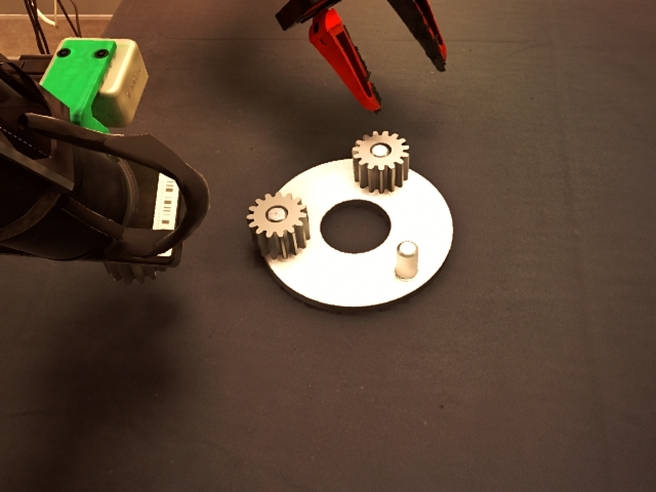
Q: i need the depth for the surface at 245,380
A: ~0.400 meters
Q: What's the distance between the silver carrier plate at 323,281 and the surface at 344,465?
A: ~0.123 meters
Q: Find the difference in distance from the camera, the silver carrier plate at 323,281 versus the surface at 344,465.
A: ~0.070 meters
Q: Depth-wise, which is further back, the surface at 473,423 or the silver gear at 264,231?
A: the silver gear at 264,231
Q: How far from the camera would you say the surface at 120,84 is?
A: ~0.313 meters
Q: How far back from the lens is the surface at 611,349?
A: ~0.395 meters
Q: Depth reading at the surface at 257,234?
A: ~0.430 meters
